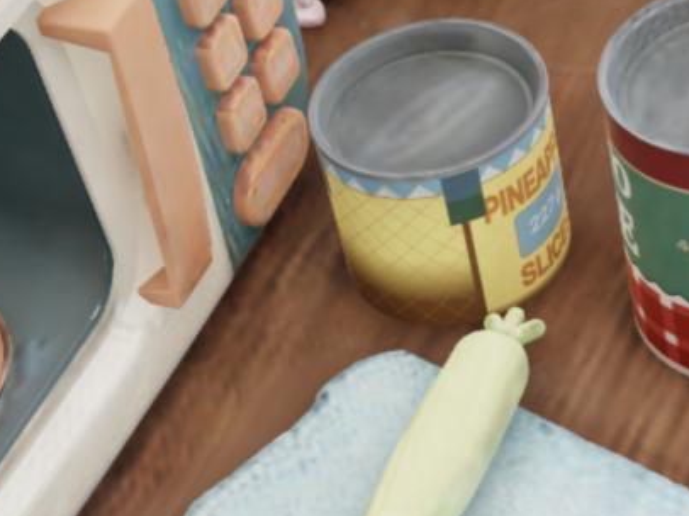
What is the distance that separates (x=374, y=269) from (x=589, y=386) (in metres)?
0.068

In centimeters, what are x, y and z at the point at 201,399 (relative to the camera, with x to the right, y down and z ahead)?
(-4.0, 3.9, 57.6)

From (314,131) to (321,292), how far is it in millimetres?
58

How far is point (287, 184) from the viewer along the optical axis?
0.604 metres

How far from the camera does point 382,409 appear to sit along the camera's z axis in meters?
0.548

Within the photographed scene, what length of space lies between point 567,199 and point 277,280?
0.288 ft

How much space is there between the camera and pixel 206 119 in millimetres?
566

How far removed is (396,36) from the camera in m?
0.586

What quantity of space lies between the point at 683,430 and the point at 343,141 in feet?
0.395

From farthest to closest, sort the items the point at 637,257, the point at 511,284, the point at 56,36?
1. the point at 511,284
2. the point at 637,257
3. the point at 56,36

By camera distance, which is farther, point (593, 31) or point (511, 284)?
point (593, 31)

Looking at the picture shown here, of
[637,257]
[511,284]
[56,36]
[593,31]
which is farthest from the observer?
[593,31]

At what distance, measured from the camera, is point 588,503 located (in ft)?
1.668

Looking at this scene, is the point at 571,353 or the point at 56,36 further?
the point at 571,353

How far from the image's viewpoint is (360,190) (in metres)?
0.552

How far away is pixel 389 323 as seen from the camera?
584mm

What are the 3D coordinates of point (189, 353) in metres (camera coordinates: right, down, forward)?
(-0.044, 0.027, 0.591)

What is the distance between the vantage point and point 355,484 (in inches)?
20.92

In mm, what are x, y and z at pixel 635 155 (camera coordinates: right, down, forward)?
(70, -25, 502)

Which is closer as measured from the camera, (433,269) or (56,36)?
(56,36)

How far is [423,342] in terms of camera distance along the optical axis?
1.889 feet

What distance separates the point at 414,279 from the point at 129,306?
78 mm

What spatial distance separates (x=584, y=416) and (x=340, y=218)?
0.087 meters
